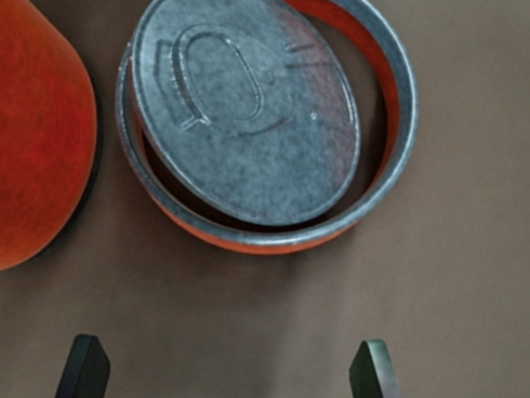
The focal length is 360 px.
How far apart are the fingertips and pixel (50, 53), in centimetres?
15.1cm.
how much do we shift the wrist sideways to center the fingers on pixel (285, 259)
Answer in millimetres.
Right: 31mm.
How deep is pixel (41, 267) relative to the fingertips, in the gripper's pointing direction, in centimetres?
7.9cm.
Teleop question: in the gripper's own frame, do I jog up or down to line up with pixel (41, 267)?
Down.
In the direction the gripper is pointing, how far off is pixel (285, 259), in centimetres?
8.4cm.
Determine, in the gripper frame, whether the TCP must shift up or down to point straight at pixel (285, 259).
Down.
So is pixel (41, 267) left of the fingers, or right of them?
Left.
